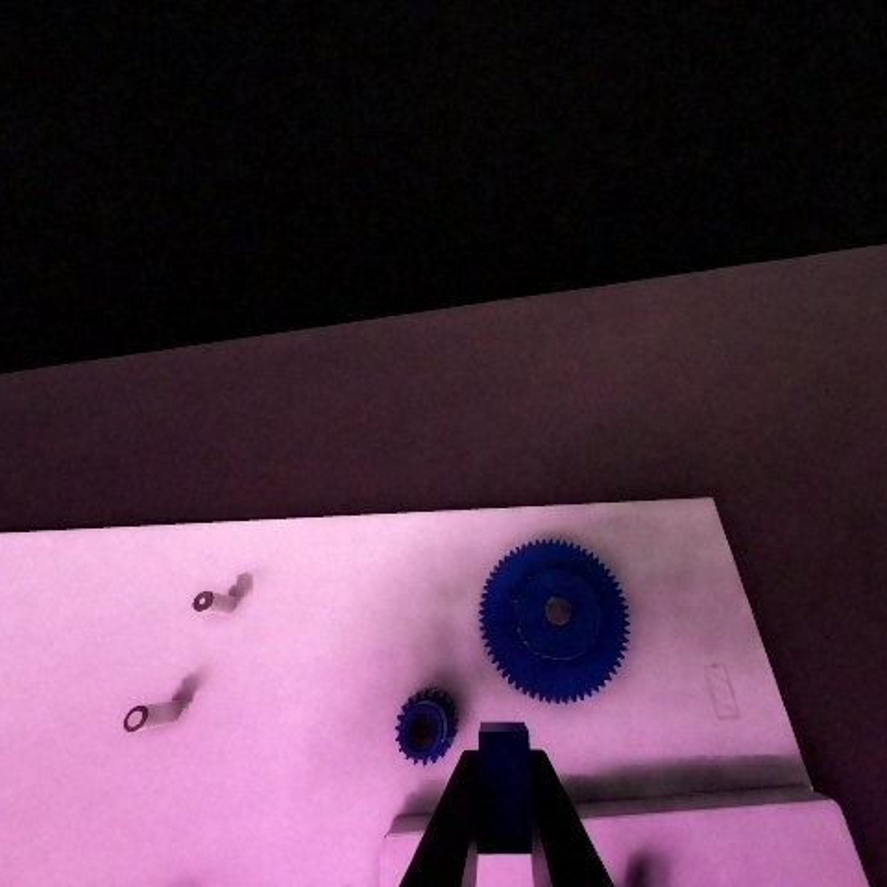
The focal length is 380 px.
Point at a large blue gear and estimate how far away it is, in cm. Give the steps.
Pixel: (594, 599)
Endpoints: (487, 654), (617, 589)
Size in pixels = √((617 − 487)² + (654 − 589)²) = 145 px
Physical size ≈ 6.0 cm
Distance from the camera = focal length × physical size ÷ size in pixels = 380 × 6.0 ÷ 145 = 15.7 cm
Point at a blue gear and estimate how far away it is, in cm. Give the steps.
Pixel: (418, 747)
Endpoints: (397, 715), (452, 737)
Size in pixels = √((452 − 397)² + (737 − 715)²) = 59 px
Physical size ≈ 2.2 cm
Distance from the camera = focal length × physical size ÷ size in pixels = 380 × 2.2 ÷ 59 = 14.2 cm
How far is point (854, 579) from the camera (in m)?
0.18
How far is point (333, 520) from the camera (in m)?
0.19
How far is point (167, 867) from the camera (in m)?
0.13
